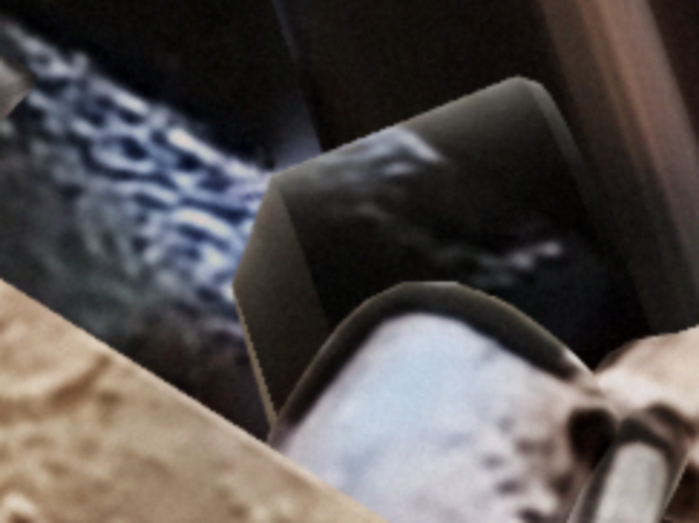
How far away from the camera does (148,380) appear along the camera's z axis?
0.978 ft

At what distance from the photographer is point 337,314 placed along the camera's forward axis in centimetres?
44.4

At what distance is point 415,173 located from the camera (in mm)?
456

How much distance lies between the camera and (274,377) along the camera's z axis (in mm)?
451

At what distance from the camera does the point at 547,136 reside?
0.454 m

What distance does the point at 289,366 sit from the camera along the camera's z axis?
44.8 cm

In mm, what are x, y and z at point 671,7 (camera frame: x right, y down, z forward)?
(32, -25, 548)

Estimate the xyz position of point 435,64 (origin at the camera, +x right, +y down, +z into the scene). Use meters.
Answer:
(0.008, -0.019, 0.530)

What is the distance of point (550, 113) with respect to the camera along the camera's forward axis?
0.459m

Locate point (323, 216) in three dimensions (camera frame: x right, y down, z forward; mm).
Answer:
(-2, -4, 455)

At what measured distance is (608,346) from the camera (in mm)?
436

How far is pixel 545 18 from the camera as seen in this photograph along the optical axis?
52.9 centimetres
